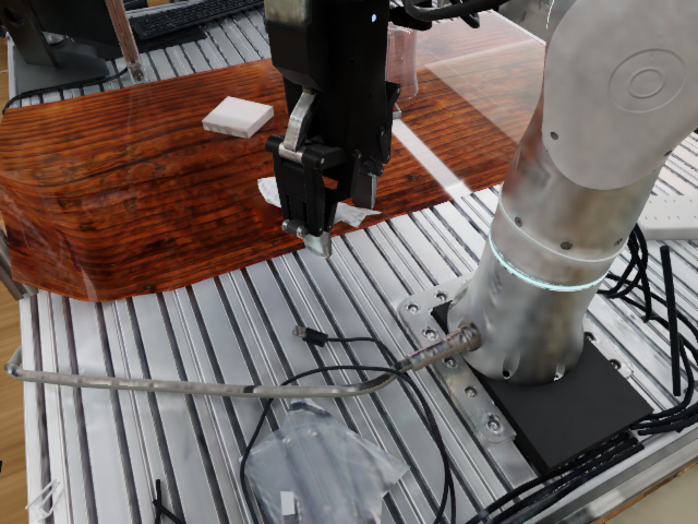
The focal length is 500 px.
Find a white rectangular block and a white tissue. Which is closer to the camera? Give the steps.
White rectangular block: pixel (249, 118), depth ≈ 96.2 cm
White tissue: pixel (352, 216), depth ≈ 40.0 cm
Comparison: 40.0 < 96.2
Closer to the camera: white tissue
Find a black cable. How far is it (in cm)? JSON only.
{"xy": [453, 521], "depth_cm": 47.6}
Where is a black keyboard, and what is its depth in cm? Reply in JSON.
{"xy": [199, 15], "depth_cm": 128.2}
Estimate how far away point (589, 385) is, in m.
0.575
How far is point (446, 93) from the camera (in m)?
1.067
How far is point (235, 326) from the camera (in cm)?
68.2
